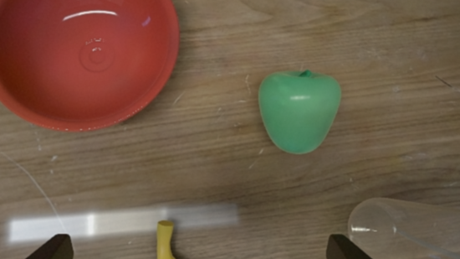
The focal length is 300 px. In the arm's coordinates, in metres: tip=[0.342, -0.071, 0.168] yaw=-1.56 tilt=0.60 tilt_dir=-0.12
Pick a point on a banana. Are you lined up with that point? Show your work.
Banana: at (163, 251)
Going straight down, the gripper lands at: (185, 195)
Error right in the picture ≈ -0.018 m
Error up in the picture ≈ -0.044 m
Picture right, in the arm's axes = (cos(yaw), sin(yaw)) = (cos(-1.56), sin(-1.56)) = (0.011, -1.000)
Picture up, in the arm's axes = (-sin(yaw), cos(yaw)) = (1.000, 0.011)
Move = error right * picture right + error up * picture up = -0.018 * (0.011, -1.000) + (-0.044) * (1.000, 0.011) = (-0.044, 0.018) m
Target = tip + move = (0.342, -0.071) + (-0.044, 0.018) = (0.298, -0.053) m
Distance to move = sqrt((-0.044)^2 + 0.018^2) = 0.048 m
Lined up (within 0.02 m)? 0.048 >= 0.02, so no
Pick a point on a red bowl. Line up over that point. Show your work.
Red bowl: at (85, 7)
Going straight down, the gripper lands at: (185, 195)
Error right in the picture ≈ -0.100 m
Error up in the picture ≈ 0.181 m
Picture right, in the arm's axes = (cos(yaw), sin(yaw)) = (cos(-1.56), sin(-1.56)) = (0.011, -1.000)
Picture up, in the arm's axes = (-sin(yaw), cos(yaw)) = (1.000, 0.011)
Move = error right * picture right + error up * picture up = -0.100 * (0.011, -1.000) + 0.181 * (1.000, 0.011) = (0.180, 0.102) m
Target = tip + move = (0.342, -0.071) + (0.180, 0.102) = (0.522, 0.031) m
Distance to move = sqrt(0.180^2 + 0.102^2) = 0.207 m
Lined up to begin with (within 0.02 m)? 0.207 >= 0.02, so no
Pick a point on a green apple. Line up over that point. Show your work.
Green apple: at (302, 106)
Going straight down, the gripper lands at: (185, 195)
Error right in the picture ≈ 0.090 m
Error up in the picture ≈ 0.073 m
Picture right, in the arm's axes = (cos(yaw), sin(yaw)) = (cos(-1.56), sin(-1.56)) = (0.011, -1.000)
Picture up, in the arm's axes = (-sin(yaw), cos(yaw)) = (1.000, 0.011)
Move = error right * picture right + error up * picture up = 0.090 * (0.011, -1.000) + 0.073 * (1.000, 0.011) = (0.074, -0.089) m
Target = tip + move = (0.342, -0.071) + (0.074, -0.089) = (0.416, -0.160) m
Distance to move = sqrt(0.074^2 + (-0.089)^2) = 0.116 m
Lined up to begin with (within 0.02 m)? 0.116 >= 0.02, so no
